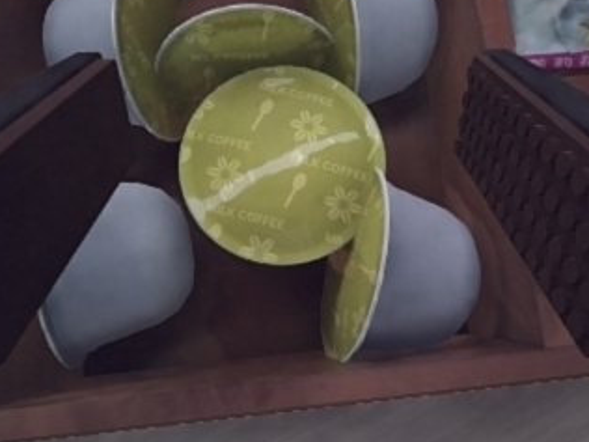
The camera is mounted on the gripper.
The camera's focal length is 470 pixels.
<question>What is the current distance between the fingertips and the green topped coffee capsule located at 319,146?</question>
<answer>2.5 centimetres</answer>
<question>What is the current distance between the fingertips and point 274,23?</question>
<answer>3.2 centimetres</answer>
